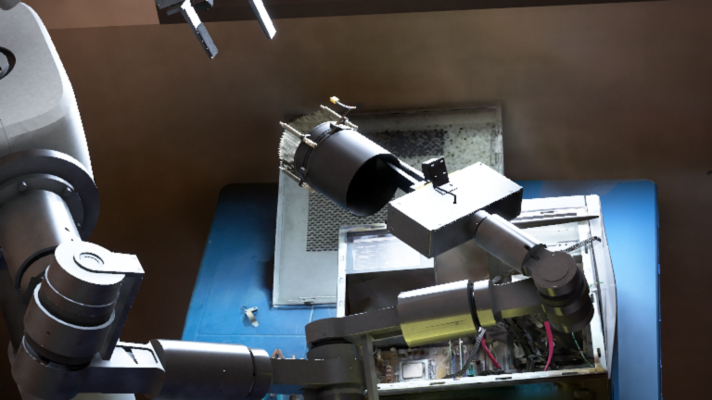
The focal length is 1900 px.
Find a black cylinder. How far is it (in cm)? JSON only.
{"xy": [347, 160], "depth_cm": 249.1}
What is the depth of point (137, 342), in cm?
355.0
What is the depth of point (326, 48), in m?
3.076
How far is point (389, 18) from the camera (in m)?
3.028
